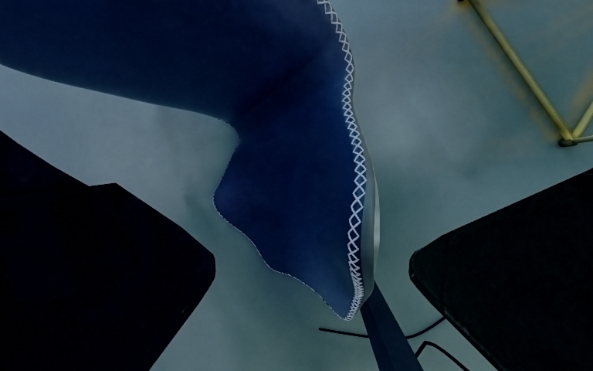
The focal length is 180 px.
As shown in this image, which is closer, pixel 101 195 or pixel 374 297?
pixel 101 195

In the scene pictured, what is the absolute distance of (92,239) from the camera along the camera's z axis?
0.108ft

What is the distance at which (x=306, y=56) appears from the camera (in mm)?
228

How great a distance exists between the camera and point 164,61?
0.780 feet

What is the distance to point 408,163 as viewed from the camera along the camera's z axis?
0.469 meters

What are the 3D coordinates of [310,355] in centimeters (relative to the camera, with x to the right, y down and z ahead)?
(4.1, 51.3, 53.8)

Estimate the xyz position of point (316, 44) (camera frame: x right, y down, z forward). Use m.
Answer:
(0.024, -0.167, 0.211)

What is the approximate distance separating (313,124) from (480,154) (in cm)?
47.9

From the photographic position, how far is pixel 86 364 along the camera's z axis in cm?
3.2

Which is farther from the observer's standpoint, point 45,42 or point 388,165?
point 388,165

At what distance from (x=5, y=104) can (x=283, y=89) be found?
991mm

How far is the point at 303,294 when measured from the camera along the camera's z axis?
0.526 meters

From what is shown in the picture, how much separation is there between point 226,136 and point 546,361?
0.571 meters

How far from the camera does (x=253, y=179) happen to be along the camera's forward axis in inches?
17.49

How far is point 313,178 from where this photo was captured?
11.11 inches

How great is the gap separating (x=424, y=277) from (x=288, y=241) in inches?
14.12

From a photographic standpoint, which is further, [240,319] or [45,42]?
[240,319]
